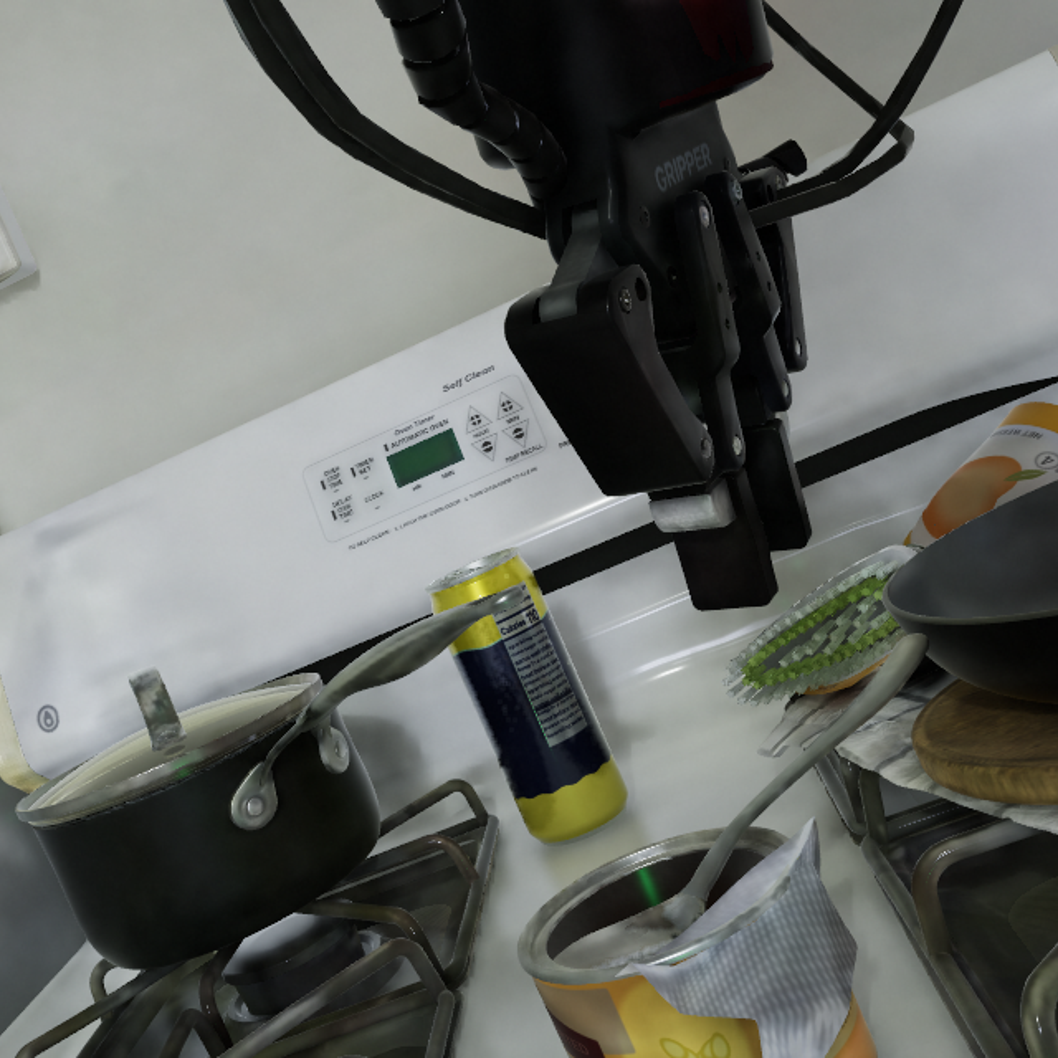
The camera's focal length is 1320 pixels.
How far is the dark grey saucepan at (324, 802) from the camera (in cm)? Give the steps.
Real size ≈ 8.0 cm
Edge pixels: (283, 724), (358, 865)
Size in the image = √((358 - 283)² + (865 - 724)²) = 160 px
Depth = focal length × real size / size in the image = 1320 × 8.0 / 160 = 66.0 cm
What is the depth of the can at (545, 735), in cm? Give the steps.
Real size ≈ 15.1 cm
Edge pixels: (469, 563), (589, 836)
Size in the image = √((589 - 469)² + (836 - 563)²) = 298 px
Depth = focal length × real size / size in the image = 1320 × 15.1 / 298 = 66.9 cm
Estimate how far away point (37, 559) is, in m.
0.862
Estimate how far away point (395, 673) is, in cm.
54.3
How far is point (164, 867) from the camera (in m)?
0.603
